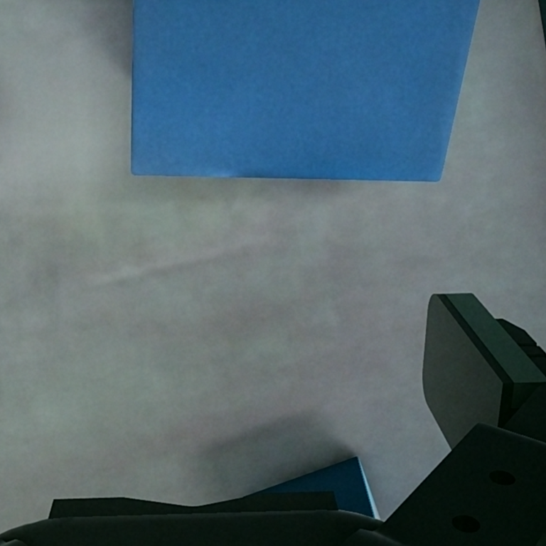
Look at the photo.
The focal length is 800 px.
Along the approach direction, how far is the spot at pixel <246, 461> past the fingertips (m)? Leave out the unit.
0.114
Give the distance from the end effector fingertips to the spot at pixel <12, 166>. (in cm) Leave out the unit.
11.3
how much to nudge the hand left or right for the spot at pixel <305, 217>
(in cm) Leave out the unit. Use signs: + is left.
-3.4
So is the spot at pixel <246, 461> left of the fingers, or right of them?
right
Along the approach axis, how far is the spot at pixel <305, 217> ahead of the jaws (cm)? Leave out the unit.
10.3
